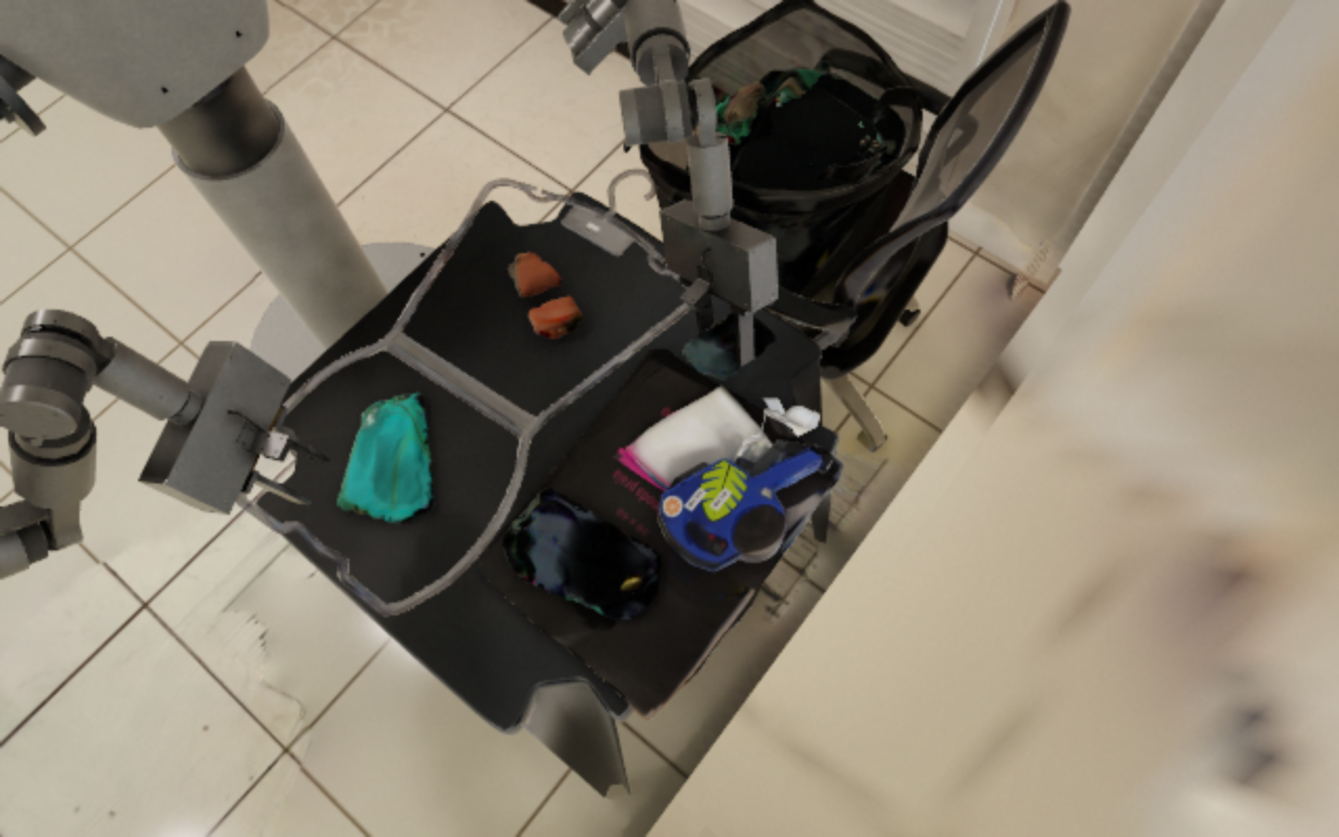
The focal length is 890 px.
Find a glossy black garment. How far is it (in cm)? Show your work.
Pixel: (620, 580)
Endpoints: (514, 521), (652, 599)
Span in pixels = √((652 − 514)² + (599 − 521)²) = 159 px
Real span ≈ 20.9 cm
Depth = focal length × real span ÷ span in pixels = 890 × 20.9 ÷ 159 = 117.0 cm
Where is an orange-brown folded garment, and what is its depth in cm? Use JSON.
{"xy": [528, 279], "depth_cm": 131.7}
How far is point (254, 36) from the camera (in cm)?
108.5
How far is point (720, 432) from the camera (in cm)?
122.6
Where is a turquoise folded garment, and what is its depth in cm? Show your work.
Pixel: (396, 459)
Endpoints: (384, 400), (384, 521)
Span in pixels = 521 − 400 = 121 px
Real span ≈ 17.4 cm
Depth = focal length × real span ÷ span in pixels = 890 × 17.4 ÷ 121 = 128.0 cm
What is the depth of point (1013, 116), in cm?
114.1
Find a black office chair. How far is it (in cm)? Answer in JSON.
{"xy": [957, 170], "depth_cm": 122.1}
